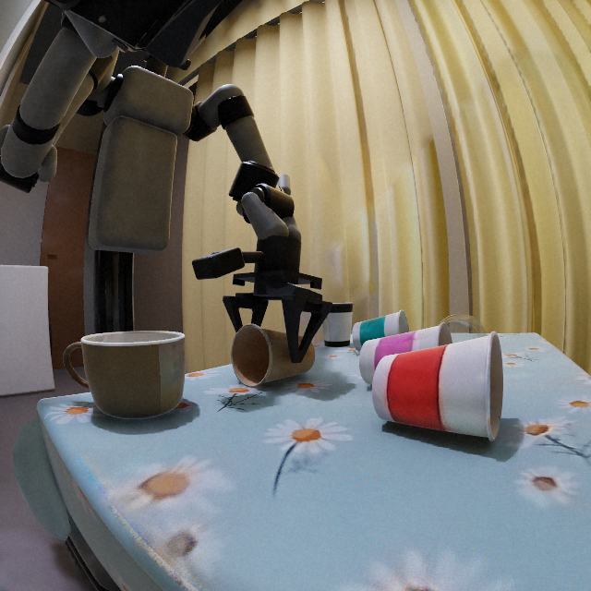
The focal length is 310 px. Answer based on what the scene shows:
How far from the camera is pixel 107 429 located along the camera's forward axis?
0.196m

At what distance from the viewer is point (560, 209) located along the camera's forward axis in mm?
836

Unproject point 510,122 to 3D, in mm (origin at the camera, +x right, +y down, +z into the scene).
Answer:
(942, -760, 957)

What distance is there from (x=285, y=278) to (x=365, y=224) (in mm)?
1074

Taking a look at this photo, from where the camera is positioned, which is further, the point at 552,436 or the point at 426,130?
the point at 426,130

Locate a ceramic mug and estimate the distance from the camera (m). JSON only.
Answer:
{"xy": [127, 367], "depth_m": 0.214}

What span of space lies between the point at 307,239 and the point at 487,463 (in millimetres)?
1484

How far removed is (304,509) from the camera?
124 millimetres

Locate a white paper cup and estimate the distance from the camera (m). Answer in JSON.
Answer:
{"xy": [426, 379], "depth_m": 0.187}

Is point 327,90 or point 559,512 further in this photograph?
point 327,90

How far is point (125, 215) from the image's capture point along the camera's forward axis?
51.5 centimetres

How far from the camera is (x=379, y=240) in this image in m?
1.340

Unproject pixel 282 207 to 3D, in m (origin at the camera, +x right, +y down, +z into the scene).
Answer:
(-0.018, -0.116, 0.390)

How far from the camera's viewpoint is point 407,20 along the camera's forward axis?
3.663ft

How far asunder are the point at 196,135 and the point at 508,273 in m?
1.241

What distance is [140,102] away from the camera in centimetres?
48.9

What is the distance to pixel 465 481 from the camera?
0.128 metres

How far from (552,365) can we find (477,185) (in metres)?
1.012

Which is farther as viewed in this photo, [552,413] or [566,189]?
[566,189]
